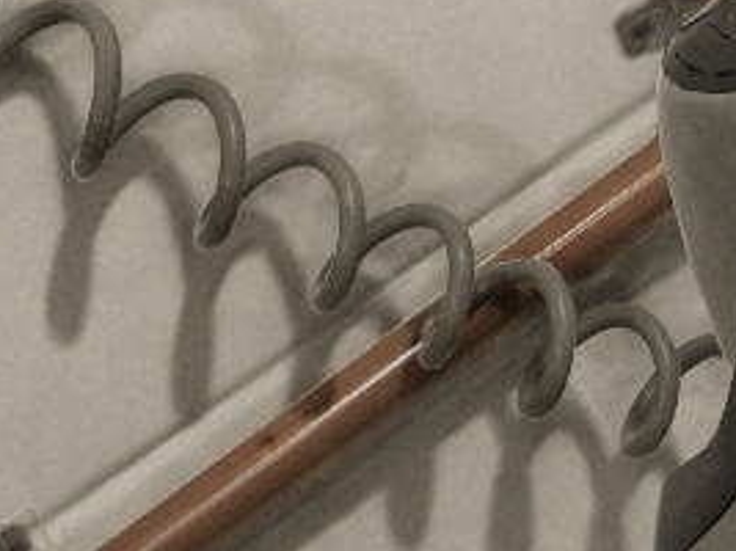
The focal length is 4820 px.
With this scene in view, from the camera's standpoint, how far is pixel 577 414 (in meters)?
1.479

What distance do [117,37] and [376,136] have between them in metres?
0.118

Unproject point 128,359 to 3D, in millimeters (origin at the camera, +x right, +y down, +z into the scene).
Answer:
(-70, 24, 1407)

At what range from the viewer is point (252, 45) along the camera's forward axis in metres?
1.401

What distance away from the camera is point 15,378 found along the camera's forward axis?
54.80 inches

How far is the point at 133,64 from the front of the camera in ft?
4.547

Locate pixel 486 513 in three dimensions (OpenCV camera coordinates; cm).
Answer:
(3.6, 7.3, 147.3)

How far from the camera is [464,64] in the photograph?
1434 millimetres

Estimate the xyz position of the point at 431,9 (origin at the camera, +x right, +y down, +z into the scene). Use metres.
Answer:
(0.019, -0.079, 1.425)

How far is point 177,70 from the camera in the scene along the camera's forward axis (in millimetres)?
1393

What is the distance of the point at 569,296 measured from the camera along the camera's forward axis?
55.37 inches

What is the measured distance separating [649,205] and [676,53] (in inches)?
14.21

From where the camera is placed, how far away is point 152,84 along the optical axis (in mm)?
1371

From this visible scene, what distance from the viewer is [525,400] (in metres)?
1.422
